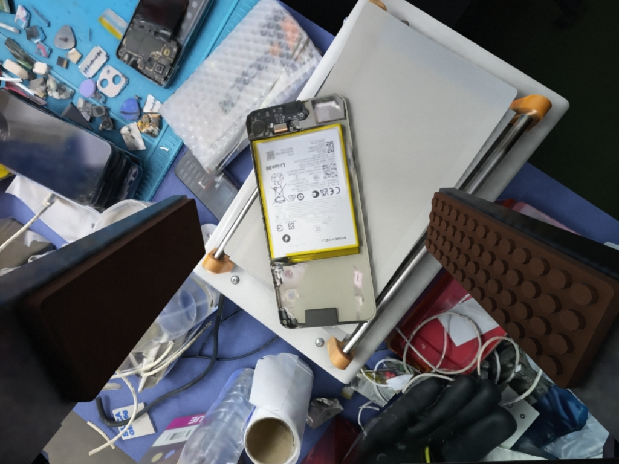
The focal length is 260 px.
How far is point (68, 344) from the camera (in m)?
0.039
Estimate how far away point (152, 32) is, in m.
0.312
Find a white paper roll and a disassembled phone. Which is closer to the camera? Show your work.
White paper roll: pixel (285, 378), depth ≈ 27.5 cm
Disassembled phone: pixel (163, 34), depth ≈ 31.0 cm
Comparison: 27.5 < 31.0
Closer to the camera: white paper roll
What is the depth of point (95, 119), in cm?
34.1
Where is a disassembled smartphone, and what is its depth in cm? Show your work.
Pixel: (336, 264)
Edge pixels: (294, 100), (331, 325)
Size in the image = sqrt((331 - 294)^2 + (325 - 100)^2) = 228 px
Actual size ≈ 16.8 cm
Depth = focal length * actual size / size in the image = 260 * 16.8 / 228 = 19.2 cm
